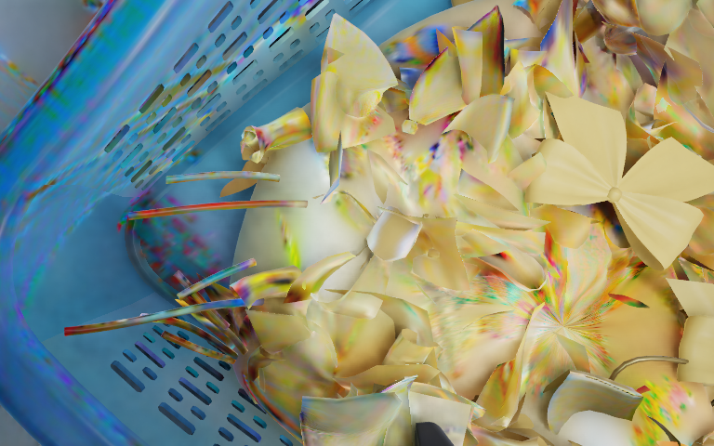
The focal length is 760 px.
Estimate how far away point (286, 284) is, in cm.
15.6
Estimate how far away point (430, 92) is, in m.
0.17
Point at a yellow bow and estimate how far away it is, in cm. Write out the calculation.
Position in the image: (596, 141)
Opposite edges: (543, 140), (699, 222)
Apparent span = √((699 − 543)² + (222 − 140)²) = 176 px
Physical span ≈ 3.7 cm
Depth = focal length × physical span ÷ apparent span = 760 × 3.7 ÷ 176 = 16.0 cm
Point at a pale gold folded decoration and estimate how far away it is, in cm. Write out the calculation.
Position in the image: (575, 398)
Opposite edges: (549, 404), (633, 388)
Apparent span = √((633 − 549)² + (404 − 388)²) = 86 px
Physical span ≈ 1.7 cm
Depth = focal length × physical span ÷ apparent span = 760 × 1.7 ÷ 86 = 15.0 cm
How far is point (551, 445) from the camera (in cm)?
16.2
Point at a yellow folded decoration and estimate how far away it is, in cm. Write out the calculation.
Position in the image: (346, 95)
Opposite edges: (354, 25), (354, 145)
Apparent span = 145 − 25 = 120 px
Physical span ≈ 2.6 cm
Depth = focal length × physical span ÷ apparent span = 760 × 2.6 ÷ 120 = 16.5 cm
